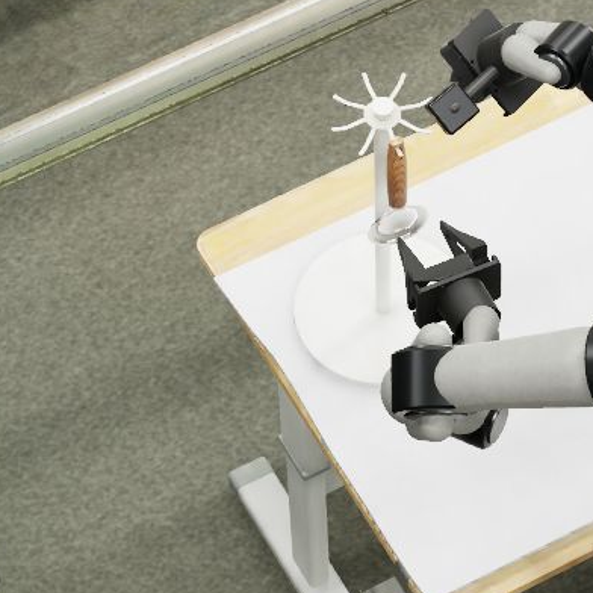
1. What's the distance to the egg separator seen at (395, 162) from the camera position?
4.27m
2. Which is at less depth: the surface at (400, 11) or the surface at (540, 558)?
the surface at (540, 558)
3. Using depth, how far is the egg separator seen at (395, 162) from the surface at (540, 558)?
0.52m
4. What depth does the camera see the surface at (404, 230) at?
4.42m
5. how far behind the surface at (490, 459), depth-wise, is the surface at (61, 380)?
0.77m
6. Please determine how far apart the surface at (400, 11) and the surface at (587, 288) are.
1.06m
